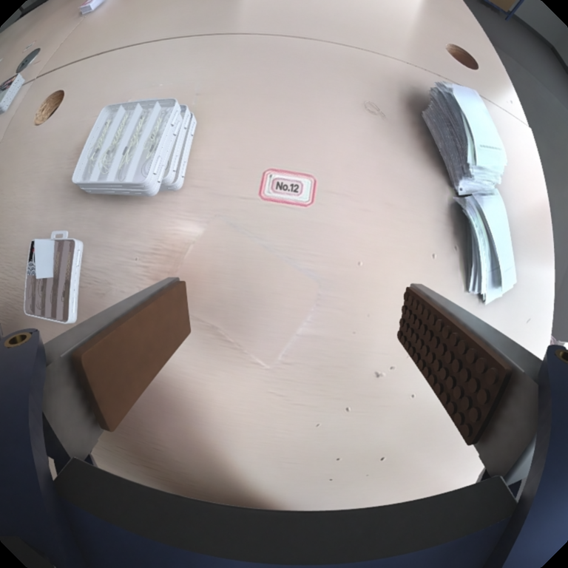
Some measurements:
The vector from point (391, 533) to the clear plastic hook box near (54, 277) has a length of 23.7 cm.
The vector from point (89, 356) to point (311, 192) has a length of 16.4 cm.
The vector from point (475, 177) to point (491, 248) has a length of 5.8 cm.
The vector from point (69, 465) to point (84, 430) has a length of 3.0 cm.
